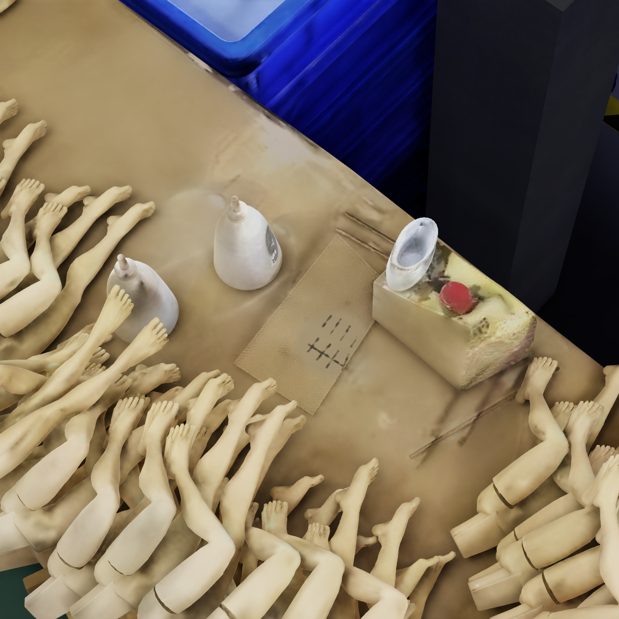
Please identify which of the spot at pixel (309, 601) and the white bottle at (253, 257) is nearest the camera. the spot at pixel (309, 601)
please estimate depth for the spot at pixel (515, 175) 1390 millimetres
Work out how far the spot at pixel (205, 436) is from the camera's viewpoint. 937 millimetres
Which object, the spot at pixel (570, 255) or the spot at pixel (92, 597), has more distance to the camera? the spot at pixel (570, 255)
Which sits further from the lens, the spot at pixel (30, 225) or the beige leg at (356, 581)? the spot at pixel (30, 225)
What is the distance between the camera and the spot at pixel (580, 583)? 823 millimetres
